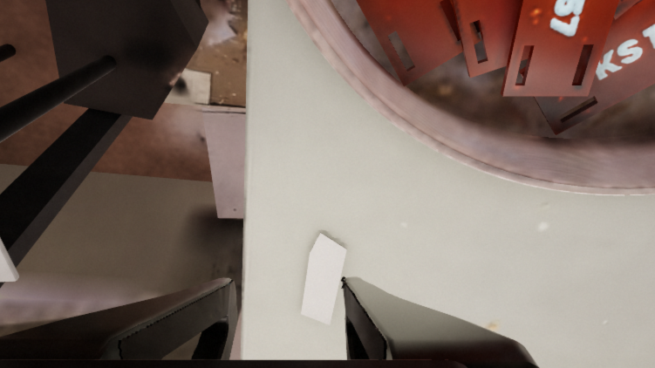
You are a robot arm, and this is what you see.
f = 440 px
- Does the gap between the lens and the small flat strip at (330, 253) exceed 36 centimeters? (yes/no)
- No
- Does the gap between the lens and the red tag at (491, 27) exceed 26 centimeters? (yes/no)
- No
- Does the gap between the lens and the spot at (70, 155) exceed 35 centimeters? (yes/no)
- Yes
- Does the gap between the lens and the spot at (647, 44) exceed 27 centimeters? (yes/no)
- No
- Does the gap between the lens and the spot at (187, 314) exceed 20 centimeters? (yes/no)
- No
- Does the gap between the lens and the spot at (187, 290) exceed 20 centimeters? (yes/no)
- No
